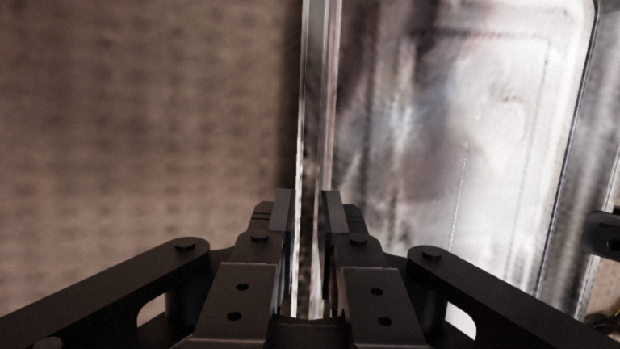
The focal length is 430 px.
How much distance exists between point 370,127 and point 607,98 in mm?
126

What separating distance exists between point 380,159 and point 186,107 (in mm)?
81

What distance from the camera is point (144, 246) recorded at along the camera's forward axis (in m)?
0.162

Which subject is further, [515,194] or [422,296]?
[515,194]

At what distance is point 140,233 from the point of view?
0.160 metres

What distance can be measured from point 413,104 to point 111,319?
0.138 m

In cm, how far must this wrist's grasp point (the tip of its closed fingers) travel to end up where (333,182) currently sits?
3.0

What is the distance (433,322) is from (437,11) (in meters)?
0.122

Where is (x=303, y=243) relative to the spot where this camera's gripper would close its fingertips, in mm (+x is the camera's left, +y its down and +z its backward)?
(2, 8, -5)

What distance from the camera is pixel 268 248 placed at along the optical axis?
109mm

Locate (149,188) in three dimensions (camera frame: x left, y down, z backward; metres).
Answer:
(0.058, 0.005, -0.156)

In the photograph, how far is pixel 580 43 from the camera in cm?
20.6

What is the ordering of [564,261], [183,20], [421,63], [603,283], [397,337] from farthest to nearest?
[603,283], [564,261], [421,63], [183,20], [397,337]

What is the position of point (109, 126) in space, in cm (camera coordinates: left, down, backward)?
(6.7, -1.6, -14.4)

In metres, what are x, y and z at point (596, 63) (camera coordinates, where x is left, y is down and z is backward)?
(-0.139, -0.054, -0.210)

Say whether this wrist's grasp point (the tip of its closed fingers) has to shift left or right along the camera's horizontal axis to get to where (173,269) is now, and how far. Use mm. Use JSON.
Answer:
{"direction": "left", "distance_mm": 30}

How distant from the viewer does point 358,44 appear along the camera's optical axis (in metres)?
0.163

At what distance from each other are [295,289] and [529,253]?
147mm

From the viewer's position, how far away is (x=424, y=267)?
0.103 meters

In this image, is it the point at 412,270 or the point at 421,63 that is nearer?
the point at 412,270

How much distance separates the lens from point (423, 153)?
7.47 inches

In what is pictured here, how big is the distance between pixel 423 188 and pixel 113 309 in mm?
143

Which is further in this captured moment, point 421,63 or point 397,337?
point 421,63

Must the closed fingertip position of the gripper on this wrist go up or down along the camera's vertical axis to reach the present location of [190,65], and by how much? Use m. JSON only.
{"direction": "up", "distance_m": 0.055}

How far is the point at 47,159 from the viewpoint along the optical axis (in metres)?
0.140

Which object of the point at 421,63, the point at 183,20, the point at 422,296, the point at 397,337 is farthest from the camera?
the point at 421,63

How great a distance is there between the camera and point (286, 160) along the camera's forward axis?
176 mm
